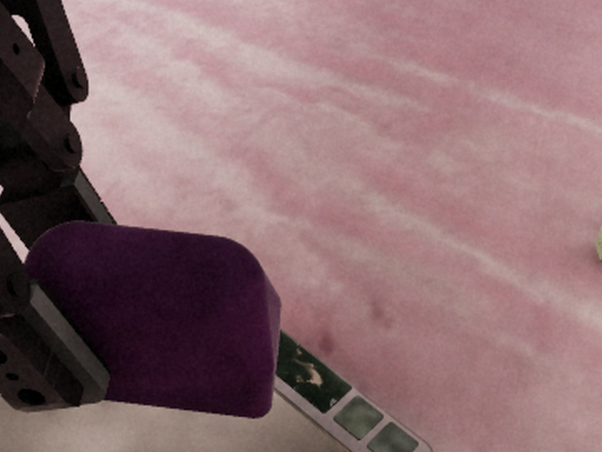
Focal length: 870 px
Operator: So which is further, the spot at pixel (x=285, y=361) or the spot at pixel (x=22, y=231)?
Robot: I'd go with the spot at pixel (x=285, y=361).
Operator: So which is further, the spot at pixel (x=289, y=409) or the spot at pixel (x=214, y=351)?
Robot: I'd go with the spot at pixel (x=289, y=409).
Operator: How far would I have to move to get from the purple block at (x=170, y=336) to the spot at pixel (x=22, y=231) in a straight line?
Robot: Around 5.0cm, point to point.
